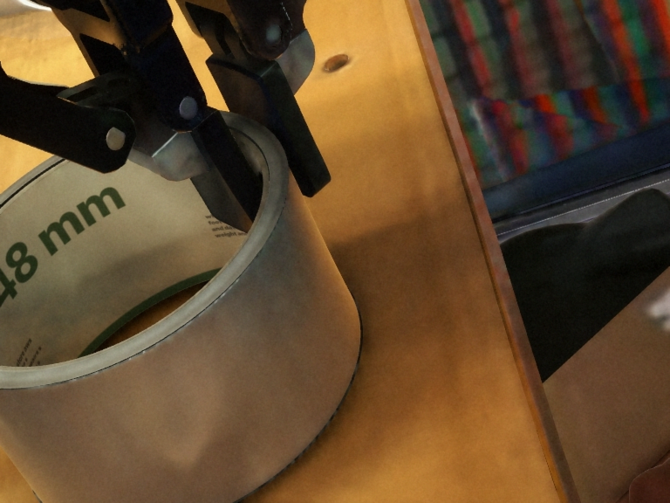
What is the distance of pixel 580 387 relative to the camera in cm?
125.5

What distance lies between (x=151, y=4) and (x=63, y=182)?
7.9cm

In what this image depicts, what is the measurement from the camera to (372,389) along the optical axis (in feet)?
1.358

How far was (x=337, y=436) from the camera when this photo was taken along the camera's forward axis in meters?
0.407

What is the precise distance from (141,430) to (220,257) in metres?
0.087

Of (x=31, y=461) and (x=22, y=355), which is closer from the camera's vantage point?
(x=31, y=461)

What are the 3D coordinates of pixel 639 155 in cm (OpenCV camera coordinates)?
(28.6, -9.0, 168.4)

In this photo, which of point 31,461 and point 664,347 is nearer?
point 31,461

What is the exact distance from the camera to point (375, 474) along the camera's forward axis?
0.393 meters

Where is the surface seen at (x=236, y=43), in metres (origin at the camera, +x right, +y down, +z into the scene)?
(-0.022, -0.047, 0.407)

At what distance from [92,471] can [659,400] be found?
0.893m

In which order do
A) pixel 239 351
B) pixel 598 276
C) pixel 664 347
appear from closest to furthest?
pixel 239 351, pixel 664 347, pixel 598 276

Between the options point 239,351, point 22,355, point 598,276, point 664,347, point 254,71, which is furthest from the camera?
point 598,276

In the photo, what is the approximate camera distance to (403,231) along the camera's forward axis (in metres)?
0.453

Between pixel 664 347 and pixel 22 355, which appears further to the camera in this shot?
pixel 664 347

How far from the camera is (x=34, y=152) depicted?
0.549 m

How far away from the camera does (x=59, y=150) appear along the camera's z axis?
0.378 metres

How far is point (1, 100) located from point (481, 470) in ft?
0.417

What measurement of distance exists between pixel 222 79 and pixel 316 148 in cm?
2.8

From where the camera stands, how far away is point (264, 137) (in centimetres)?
41.3

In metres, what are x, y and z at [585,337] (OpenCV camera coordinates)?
(0.210, 0.072, 1.500)

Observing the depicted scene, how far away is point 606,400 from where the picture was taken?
1.246m
